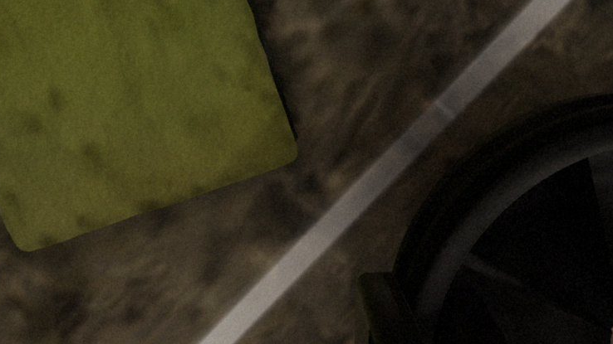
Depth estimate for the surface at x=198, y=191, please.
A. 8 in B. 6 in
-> A
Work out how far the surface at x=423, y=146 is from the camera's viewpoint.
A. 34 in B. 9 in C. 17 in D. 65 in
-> B
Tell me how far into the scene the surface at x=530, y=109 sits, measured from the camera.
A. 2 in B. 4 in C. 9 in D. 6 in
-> C
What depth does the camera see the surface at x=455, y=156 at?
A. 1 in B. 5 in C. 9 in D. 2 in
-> C
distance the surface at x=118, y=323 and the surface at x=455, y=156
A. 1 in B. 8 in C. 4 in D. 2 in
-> C
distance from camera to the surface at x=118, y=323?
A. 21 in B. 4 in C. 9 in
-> C
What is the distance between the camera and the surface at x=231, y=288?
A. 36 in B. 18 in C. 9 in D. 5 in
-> C
